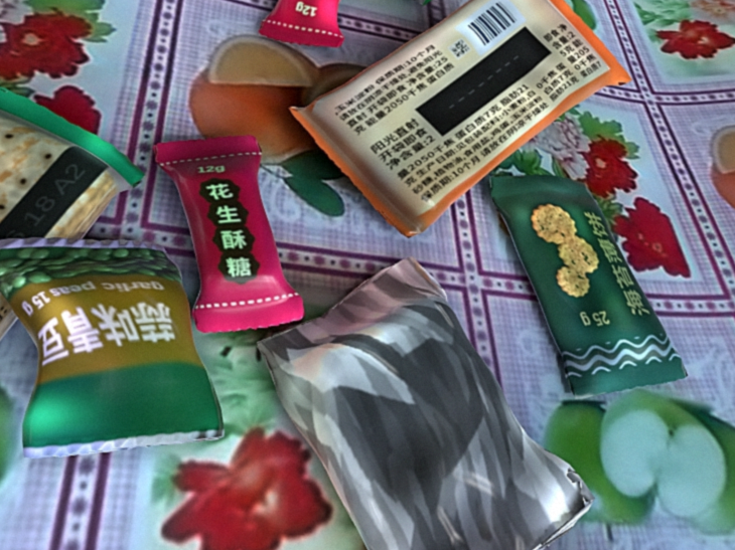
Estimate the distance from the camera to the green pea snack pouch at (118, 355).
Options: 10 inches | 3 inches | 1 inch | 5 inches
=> 5 inches
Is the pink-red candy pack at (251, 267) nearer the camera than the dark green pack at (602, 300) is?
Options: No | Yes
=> Yes
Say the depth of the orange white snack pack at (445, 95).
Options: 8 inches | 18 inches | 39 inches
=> 8 inches
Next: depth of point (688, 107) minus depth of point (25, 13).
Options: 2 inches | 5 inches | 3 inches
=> 5 inches
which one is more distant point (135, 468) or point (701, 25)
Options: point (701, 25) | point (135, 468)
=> point (701, 25)
